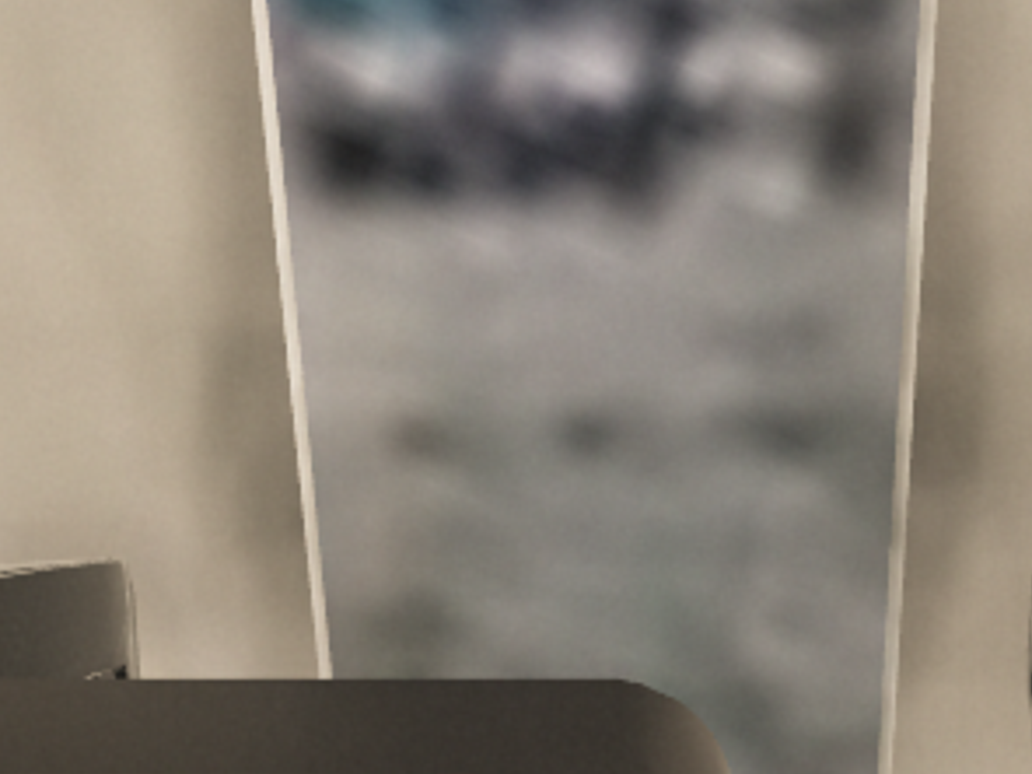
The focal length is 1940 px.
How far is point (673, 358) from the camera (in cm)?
14.4
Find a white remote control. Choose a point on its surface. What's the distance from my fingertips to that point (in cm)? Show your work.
Where the fingertips would meet: at (590, 644), depth ~ 16.7 cm
White remote control: at (673, 138), depth ~ 13.5 cm
Forward = object depth - fingertip depth = 13.5 - 16.7 = -3.2 cm
Right of the fingertips ~ 0.7 cm
Down from the fingertips ~ -4.0 cm
Total distance = sqrt(forward**2 + right**2 + down**2) = sqrt((-3.2)**2 + 0.7**2 + (-4.0)**2) = 5.2 cm
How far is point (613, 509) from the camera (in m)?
0.150
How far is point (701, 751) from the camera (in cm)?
8.4
